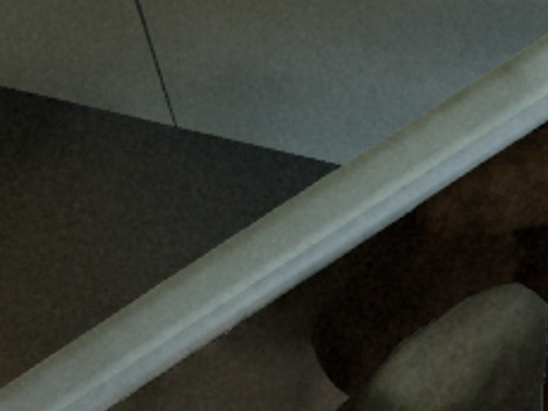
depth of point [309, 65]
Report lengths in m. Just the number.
0.896
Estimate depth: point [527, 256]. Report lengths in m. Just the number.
0.156
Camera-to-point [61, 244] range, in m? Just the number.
1.263
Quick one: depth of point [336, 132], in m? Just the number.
1.154
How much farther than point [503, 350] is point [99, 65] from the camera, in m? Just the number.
0.968
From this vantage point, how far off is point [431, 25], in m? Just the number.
0.729
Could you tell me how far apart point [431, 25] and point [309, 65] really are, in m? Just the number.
0.219
